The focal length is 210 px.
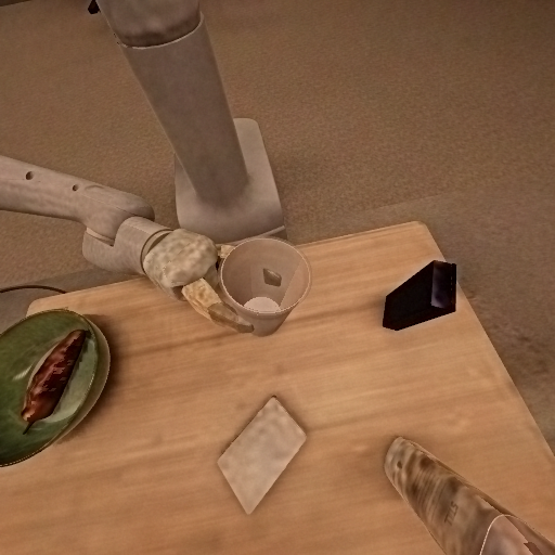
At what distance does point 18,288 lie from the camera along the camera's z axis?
0.962 metres

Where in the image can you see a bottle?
(448, 497)

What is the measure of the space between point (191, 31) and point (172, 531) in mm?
732

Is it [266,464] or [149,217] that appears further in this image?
[149,217]

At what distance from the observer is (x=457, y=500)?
16.5 centimetres

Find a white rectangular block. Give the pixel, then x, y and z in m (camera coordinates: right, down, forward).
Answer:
(250, 467), at (-0.034, 0.246, 0.271)

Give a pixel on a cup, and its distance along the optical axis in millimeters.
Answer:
(255, 304), 322 millimeters

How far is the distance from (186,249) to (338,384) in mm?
292

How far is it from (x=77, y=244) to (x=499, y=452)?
1.544 meters

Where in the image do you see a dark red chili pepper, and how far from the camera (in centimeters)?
(56, 379), 32.0 centimeters

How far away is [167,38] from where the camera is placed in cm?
32.9

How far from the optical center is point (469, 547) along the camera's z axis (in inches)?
5.55

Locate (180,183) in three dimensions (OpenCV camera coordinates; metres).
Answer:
(-0.340, -0.329, 0.736)

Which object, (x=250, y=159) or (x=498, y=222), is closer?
(x=250, y=159)

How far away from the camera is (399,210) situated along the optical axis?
957 millimetres

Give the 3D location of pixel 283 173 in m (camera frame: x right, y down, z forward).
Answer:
(0.031, -0.545, 1.104)

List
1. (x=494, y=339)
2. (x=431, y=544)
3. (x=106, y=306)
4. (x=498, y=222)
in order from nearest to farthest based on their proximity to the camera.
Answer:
(x=431, y=544), (x=106, y=306), (x=494, y=339), (x=498, y=222)

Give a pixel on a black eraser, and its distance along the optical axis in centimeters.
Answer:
[405,302], 27.8 centimeters

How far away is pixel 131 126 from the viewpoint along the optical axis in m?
1.380

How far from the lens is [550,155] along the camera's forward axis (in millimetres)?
1003

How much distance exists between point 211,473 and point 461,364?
1.289ft

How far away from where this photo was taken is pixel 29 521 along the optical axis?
11.30 inches
